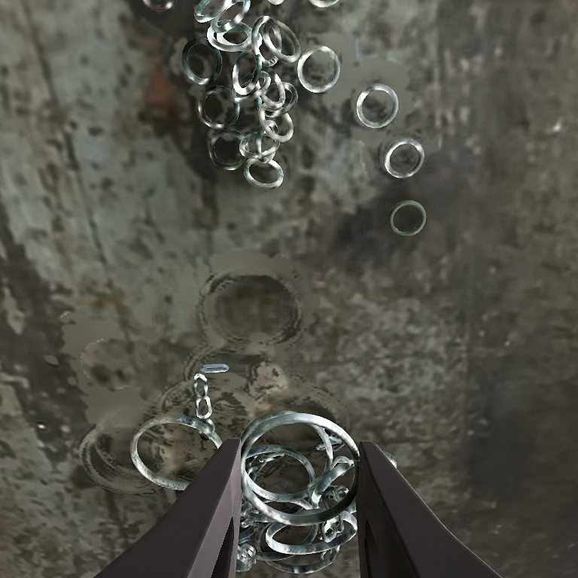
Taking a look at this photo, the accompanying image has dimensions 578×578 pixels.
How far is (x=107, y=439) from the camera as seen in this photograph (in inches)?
5.62

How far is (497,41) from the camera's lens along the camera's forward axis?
9.7 centimetres

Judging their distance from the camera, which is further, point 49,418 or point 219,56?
point 49,418

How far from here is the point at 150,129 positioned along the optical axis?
0.104m

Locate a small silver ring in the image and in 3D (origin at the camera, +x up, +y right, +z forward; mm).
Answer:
[418, 165], at (26, 27, 105)

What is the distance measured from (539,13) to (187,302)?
0.316ft

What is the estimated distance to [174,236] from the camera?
0.115m

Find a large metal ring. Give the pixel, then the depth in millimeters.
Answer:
(273, 513), 106 millimeters

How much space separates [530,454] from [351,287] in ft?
0.255

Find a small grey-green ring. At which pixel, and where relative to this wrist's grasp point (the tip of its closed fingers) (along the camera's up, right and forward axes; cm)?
[393, 211], offset (5.4, 2.1, 0.5)

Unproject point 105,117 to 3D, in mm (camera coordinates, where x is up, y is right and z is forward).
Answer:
(36, -38, 103)

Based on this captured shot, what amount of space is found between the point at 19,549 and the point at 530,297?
0.175m

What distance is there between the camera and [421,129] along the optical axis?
10.5 centimetres

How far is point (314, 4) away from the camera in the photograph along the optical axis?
9.2 cm

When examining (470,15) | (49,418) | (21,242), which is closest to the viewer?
(470,15)

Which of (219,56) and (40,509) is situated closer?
(219,56)

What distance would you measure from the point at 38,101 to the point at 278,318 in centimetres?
7.1

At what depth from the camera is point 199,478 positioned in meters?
0.083

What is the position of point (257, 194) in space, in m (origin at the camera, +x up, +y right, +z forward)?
(0.021, -0.007, 0.111)

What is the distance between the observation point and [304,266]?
0.389 ft
